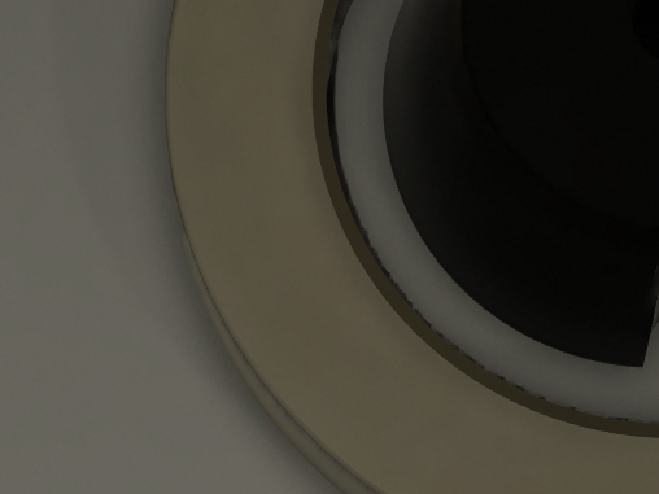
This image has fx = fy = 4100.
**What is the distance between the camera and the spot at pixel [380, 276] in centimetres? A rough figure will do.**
Roughly 46 cm from the viewpoint.

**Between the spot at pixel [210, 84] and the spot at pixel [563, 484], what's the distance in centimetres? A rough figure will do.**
I'd say 6 cm.

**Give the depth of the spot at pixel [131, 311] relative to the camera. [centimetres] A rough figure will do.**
The depth is 48 cm.

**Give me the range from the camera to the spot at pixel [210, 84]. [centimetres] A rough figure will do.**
Close to 46 cm.

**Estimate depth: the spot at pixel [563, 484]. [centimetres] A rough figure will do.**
I'd say 45 cm.

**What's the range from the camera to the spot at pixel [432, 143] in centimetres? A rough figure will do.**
46 cm.

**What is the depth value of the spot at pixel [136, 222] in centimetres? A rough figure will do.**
Depth: 48 cm.

